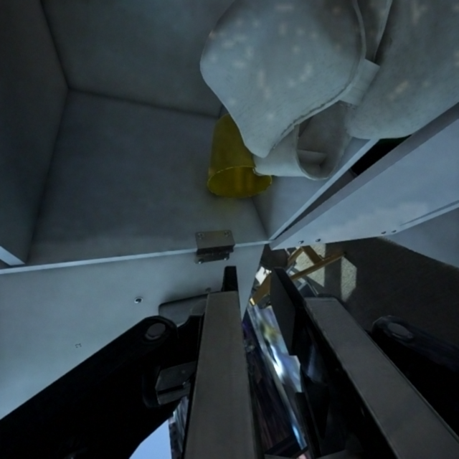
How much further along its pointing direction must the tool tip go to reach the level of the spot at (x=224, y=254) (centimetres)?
12.6 centimetres.
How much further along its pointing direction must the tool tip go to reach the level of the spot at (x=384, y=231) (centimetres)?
21.5 centimetres.
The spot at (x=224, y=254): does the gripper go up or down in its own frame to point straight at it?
Down.
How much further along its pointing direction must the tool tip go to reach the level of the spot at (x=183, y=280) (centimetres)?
11.6 centimetres.
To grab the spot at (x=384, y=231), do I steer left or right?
Right.
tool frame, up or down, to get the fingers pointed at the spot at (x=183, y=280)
Down.
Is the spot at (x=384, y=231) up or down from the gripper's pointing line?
Down.
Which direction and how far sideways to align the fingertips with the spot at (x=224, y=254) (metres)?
Left: 0.020 metres.
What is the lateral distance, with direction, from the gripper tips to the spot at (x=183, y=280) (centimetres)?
Left: 7.0 centimetres.
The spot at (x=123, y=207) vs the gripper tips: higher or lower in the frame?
Higher.
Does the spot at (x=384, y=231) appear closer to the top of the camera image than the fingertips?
Yes.
